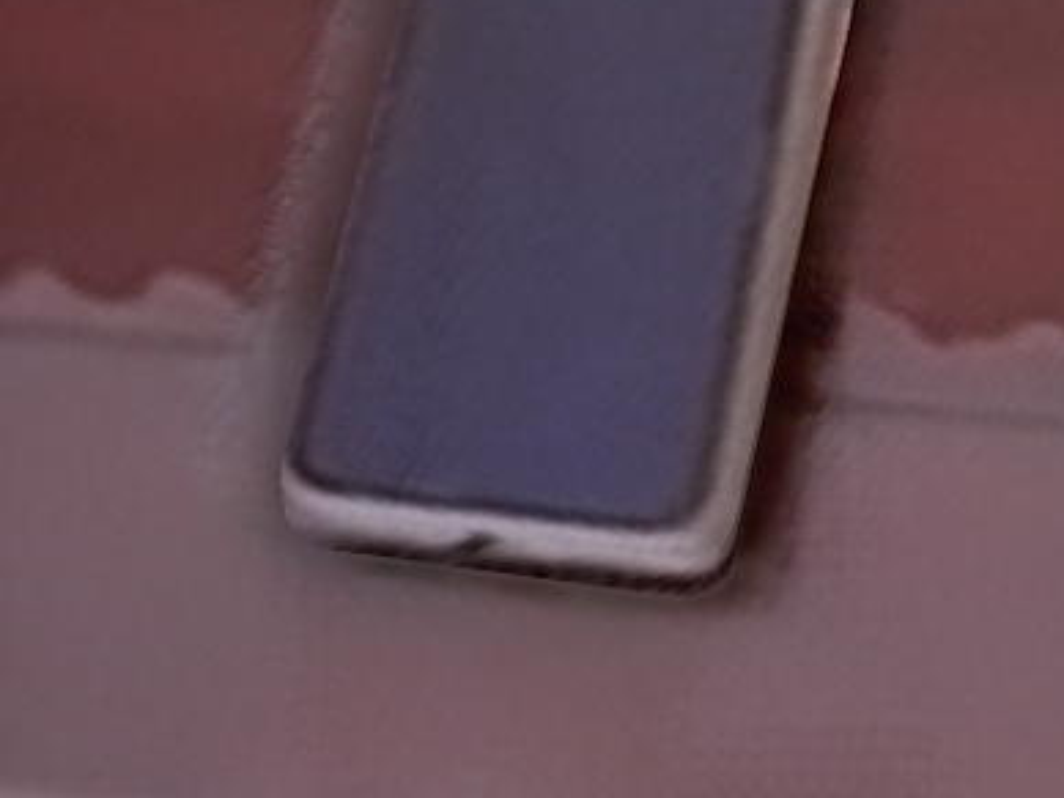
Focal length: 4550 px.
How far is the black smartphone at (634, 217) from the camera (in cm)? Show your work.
True span ≈ 7.3 cm
Edges: (362, 156), (800, 255)
Apparent span = √((800 − 362)² + (255 − 156)²) = 449 px
Depth = focal length × true span / apparent span = 4550 × 7.3 / 449 = 74.0 cm
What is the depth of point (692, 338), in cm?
70.9
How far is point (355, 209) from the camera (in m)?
0.724
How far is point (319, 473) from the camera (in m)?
0.692
